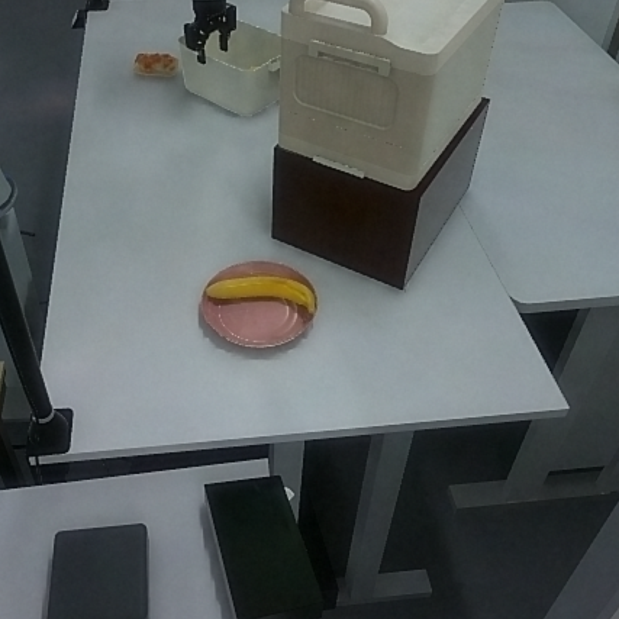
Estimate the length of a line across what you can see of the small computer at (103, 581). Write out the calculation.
True size ≈ 12.0 cm
Endpoints: (51, 583), (149, 581)
Apparent size = √((149 - 51)² + (583 - 581)²) = 98 px
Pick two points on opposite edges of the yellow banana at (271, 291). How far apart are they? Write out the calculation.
True size ≈ 16.9 cm
Endpoints: (216, 282), (314, 298)
Apparent size = √((314 - 216)² + (298 - 282)²) = 99 px
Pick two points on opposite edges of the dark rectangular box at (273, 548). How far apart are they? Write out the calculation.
True size ≈ 10.7 cm
Endpoints: (220, 562), (302, 541)
Apparent size = √((302 - 220)² + (562 - 541)²) = 85 px
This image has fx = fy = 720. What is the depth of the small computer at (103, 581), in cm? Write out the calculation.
Depth = focal length · true size / apparent size = 720 · 12.0 / 98 = 88.2 cm
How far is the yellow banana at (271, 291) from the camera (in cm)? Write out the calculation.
Depth = focal length · true size / apparent size = 720 · 16.9 / 99 = 122.9 cm
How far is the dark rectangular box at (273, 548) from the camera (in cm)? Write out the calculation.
Depth = focal length · true size / apparent size = 720 · 10.7 / 85 = 90.6 cm
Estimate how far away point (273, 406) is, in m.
1.09
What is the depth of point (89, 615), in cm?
85.9
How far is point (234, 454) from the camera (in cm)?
177.5
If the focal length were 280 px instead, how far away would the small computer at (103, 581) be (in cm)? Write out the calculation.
Depth = focal length · true size / apparent size = 280 · 12.0 / 98 = 34.3 cm
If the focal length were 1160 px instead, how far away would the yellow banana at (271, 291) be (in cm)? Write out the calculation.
Depth = focal length · true size / apparent size = 1160 · 16.9 / 99 = 198.0 cm
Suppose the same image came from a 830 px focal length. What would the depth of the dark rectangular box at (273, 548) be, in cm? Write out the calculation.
Depth = focal length · true size / apparent size = 830 · 10.7 / 85 = 104.5 cm
